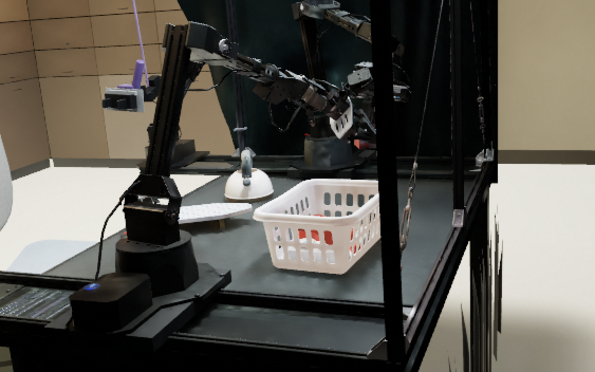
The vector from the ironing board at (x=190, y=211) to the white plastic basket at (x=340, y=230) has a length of 0.49 metres.
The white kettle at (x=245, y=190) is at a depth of 1.82 metres.
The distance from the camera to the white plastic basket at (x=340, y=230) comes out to 1.28 metres.
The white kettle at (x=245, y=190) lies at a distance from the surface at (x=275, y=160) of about 0.46 metres.
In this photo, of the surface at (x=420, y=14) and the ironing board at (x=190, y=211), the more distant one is the surface at (x=420, y=14).
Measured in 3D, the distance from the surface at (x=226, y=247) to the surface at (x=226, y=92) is 0.91 metres.
